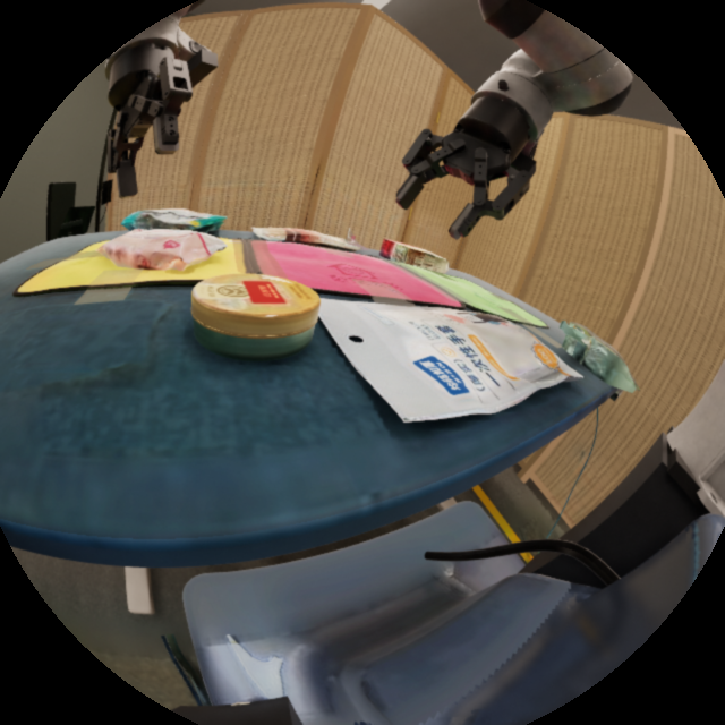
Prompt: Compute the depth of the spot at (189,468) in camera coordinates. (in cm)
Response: About 7.3 cm.

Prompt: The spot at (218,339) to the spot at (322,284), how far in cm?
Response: About 17.1 cm.

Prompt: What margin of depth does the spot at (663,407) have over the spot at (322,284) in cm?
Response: About 22.6 cm.

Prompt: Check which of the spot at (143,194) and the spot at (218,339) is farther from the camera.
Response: The spot at (143,194).

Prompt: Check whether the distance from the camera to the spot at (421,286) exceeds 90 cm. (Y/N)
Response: N.

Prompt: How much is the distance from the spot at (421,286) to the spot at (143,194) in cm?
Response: About 119.4 cm.

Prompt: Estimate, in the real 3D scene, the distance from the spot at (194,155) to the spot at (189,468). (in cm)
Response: About 118.6 cm.

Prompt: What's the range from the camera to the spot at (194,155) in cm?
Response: About 69.3 cm.

